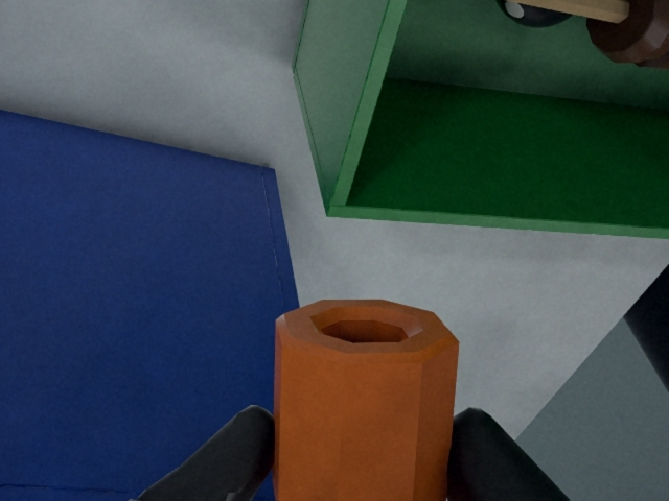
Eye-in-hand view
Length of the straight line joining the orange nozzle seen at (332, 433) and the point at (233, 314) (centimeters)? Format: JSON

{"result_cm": 11.6}

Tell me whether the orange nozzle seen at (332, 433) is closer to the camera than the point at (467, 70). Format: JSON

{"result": true}

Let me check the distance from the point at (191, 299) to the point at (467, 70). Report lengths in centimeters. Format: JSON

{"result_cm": 11.1}

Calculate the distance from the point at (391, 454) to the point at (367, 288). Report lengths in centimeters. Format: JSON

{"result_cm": 22.0}

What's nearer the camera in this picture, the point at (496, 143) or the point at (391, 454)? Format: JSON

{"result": "point at (391, 454)"}

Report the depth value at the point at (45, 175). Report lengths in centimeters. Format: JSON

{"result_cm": 22.0}

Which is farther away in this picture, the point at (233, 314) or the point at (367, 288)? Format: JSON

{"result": "point at (367, 288)"}

